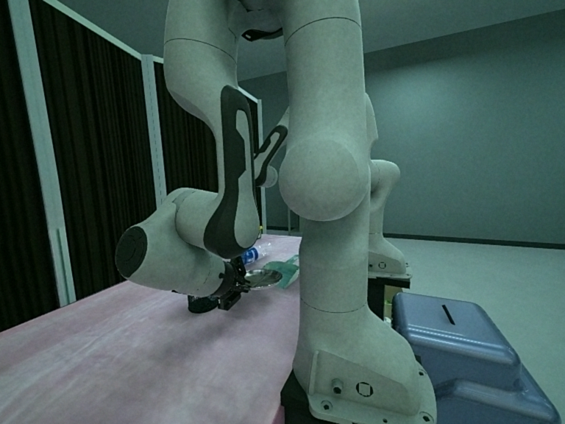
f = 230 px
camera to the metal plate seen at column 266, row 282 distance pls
I'd say 66.5 centimeters.

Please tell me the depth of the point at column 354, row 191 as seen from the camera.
24.8 centimeters, roughly.

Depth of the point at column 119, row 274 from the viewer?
The point at column 119, row 274 sits about 110.9 centimeters away.

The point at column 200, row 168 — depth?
Estimated at 146.1 centimeters.

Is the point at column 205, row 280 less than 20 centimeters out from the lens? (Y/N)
N.

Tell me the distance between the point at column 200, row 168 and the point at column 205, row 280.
Somewhere around 118.6 centimeters.

